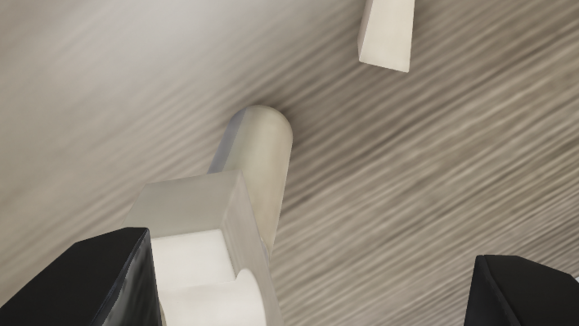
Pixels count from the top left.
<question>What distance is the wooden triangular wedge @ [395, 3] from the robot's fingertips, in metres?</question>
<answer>Approximately 0.132 metres.</answer>
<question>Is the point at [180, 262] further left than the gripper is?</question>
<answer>Yes</answer>
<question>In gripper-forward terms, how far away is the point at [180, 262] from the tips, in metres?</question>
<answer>0.037 metres.</answer>
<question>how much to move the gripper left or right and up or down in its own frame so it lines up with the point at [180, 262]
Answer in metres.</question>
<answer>0.032 metres to the left / 0.027 metres down.</answer>
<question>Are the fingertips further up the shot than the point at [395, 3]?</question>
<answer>No.</answer>
